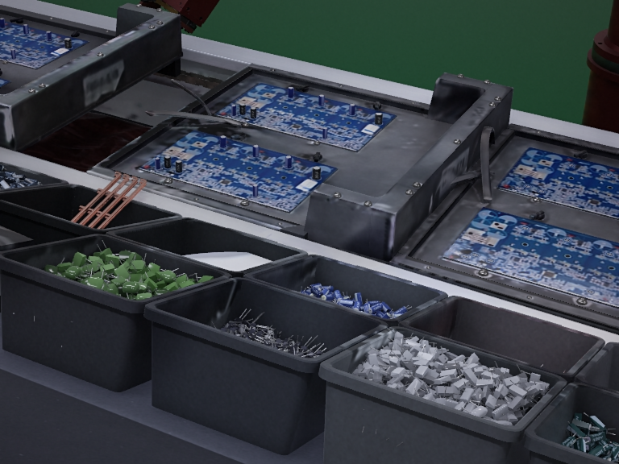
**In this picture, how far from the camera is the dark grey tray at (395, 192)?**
It's roughly 91.5cm from the lens.

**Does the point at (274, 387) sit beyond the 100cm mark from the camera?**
no

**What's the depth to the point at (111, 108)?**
140.9cm, roughly.

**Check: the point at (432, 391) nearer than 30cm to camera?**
no

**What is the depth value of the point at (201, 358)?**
Roughly 65.5cm from the viewpoint.

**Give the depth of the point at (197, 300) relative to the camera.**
It's roughly 71.6cm from the lens.

